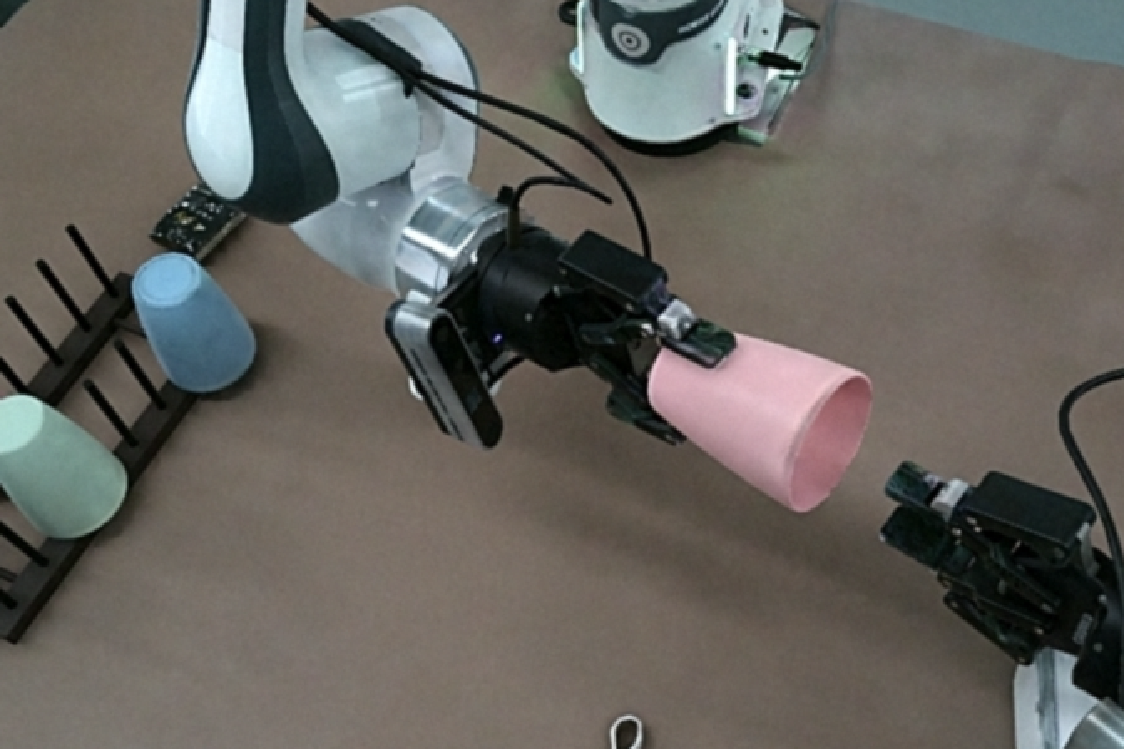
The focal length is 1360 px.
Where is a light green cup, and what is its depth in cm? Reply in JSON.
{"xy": [77, 485], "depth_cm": 103.2}
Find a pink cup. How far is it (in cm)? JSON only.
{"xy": [813, 400], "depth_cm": 69.0}
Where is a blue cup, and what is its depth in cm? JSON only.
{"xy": [183, 340], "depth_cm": 107.4}
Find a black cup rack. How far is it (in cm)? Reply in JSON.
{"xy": [114, 318], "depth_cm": 117.9}
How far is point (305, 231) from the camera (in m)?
0.885
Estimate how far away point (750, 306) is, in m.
1.157
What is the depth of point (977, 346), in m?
1.122
